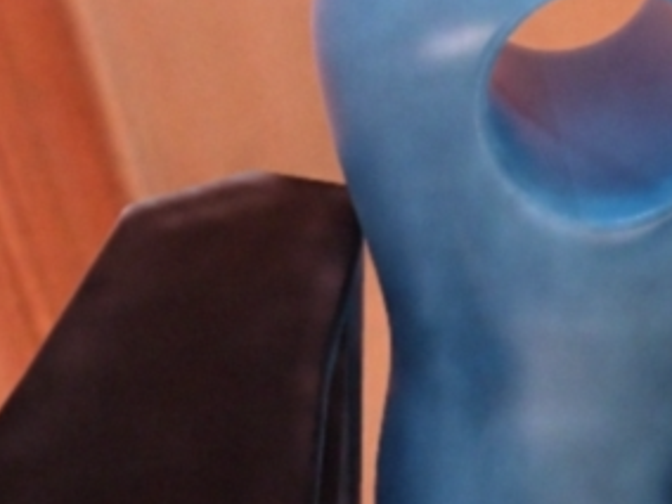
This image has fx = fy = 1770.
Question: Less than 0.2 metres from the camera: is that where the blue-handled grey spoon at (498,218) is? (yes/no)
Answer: yes

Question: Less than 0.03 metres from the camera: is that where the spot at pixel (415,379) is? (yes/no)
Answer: no

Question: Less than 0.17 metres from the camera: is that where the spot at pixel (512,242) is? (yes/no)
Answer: yes

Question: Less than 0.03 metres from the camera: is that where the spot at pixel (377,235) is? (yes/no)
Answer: no

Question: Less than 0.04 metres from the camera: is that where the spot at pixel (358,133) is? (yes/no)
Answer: no

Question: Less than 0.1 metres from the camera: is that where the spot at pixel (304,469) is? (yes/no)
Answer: yes

